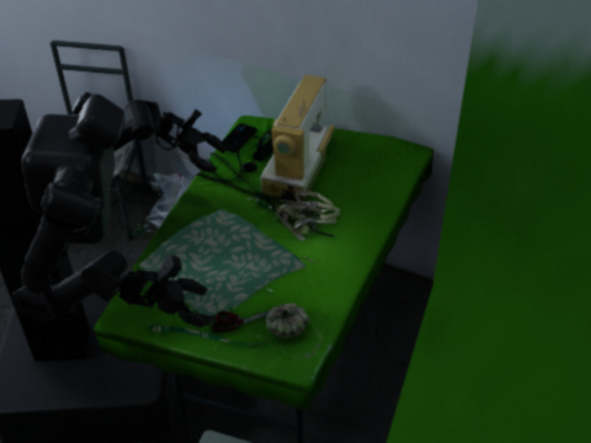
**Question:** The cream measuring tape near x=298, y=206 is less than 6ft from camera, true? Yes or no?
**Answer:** no

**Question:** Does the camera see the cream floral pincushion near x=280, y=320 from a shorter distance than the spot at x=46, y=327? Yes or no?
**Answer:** yes

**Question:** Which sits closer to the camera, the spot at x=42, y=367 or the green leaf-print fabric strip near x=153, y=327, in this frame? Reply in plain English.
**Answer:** Pretty sure it's the green leaf-print fabric strip near x=153, y=327.

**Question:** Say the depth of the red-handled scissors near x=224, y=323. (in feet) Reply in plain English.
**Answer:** It's about 7.8ft away.

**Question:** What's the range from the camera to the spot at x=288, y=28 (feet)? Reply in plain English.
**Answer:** Its depth is about 10.0ft.

